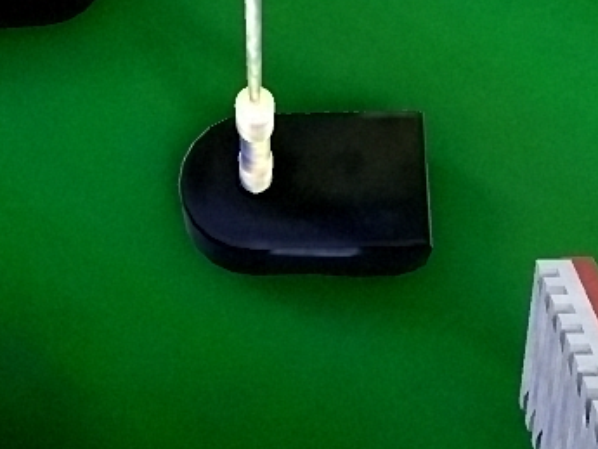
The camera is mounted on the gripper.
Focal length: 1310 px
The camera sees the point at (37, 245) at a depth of 24.5 cm.
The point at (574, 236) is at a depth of 25.7 cm.
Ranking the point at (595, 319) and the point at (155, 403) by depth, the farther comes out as the point at (155, 403).
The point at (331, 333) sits 24.6 cm from the camera.
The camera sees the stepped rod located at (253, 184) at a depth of 22.9 cm.
